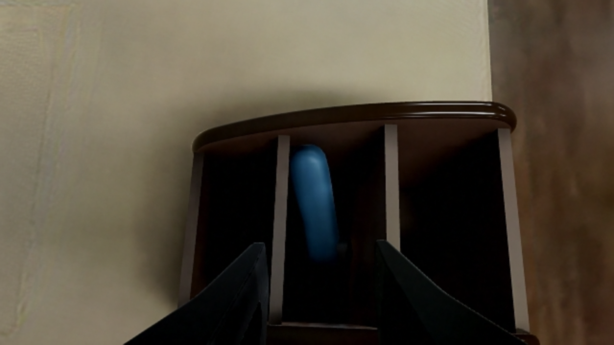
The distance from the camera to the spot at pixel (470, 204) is twenty-four centimetres.
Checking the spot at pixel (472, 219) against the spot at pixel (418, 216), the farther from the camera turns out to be the spot at pixel (418, 216).
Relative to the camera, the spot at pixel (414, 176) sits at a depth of twenty-nine centimetres.
